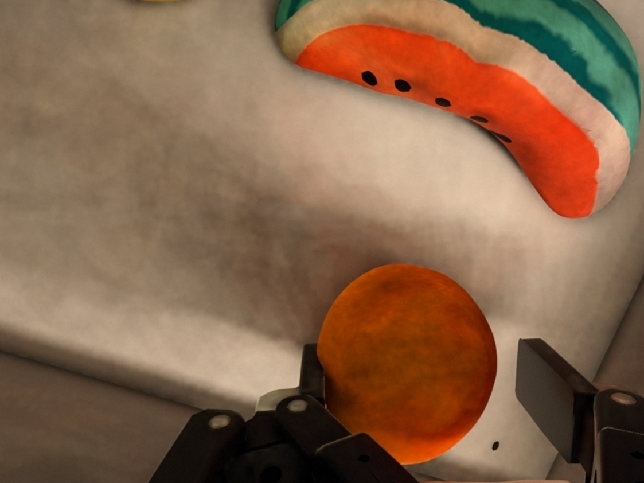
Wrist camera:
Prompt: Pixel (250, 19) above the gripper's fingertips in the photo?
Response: yes

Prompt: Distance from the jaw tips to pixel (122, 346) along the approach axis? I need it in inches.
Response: 1.0 inches

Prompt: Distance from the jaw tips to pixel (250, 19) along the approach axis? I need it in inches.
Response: 1.3 inches

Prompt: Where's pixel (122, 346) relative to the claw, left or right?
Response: left

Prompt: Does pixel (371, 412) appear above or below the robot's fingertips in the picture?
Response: below

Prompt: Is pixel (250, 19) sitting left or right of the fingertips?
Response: left

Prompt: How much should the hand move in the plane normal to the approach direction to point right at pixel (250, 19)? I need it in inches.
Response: left: 2.3 inches / up: 4.5 inches

